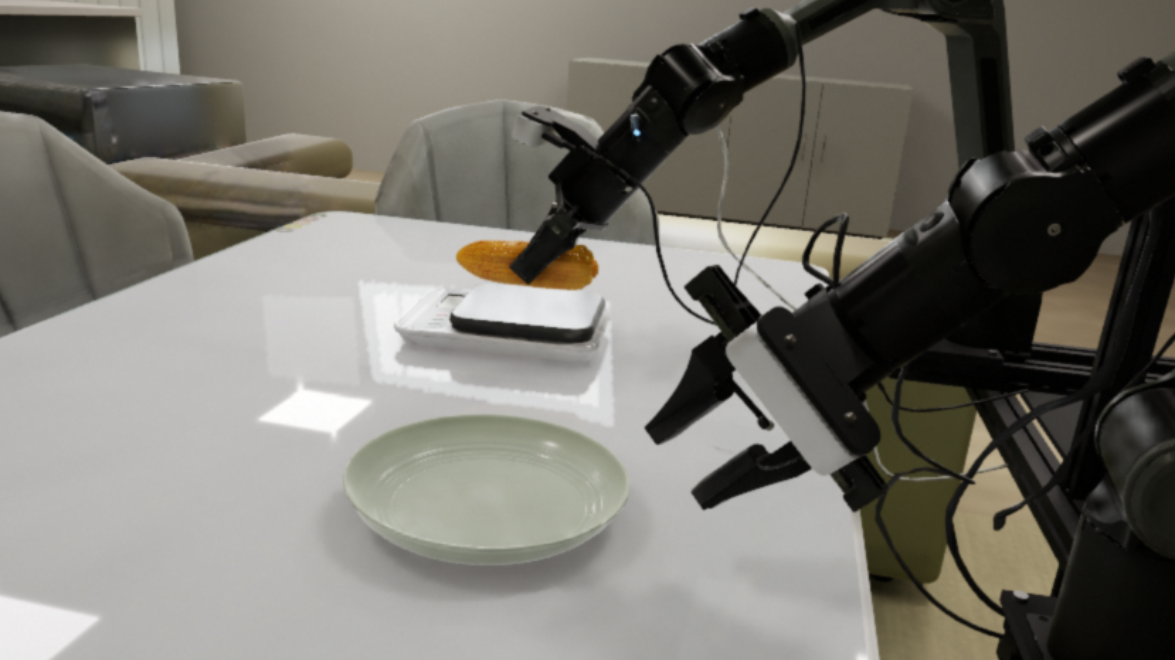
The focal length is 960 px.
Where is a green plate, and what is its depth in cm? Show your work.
Position in the image: (421, 472)
Edges: (344, 489), (628, 489)
Size in pixels = 628 - 344 = 284 px
Real size: about 18.6 cm
Distance from the camera = focal length * real size / size in pixels = 960 * 18.6 / 284 = 62.9 cm
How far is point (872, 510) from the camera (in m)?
1.865
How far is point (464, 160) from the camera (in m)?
1.644
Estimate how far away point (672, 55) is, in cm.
82.7
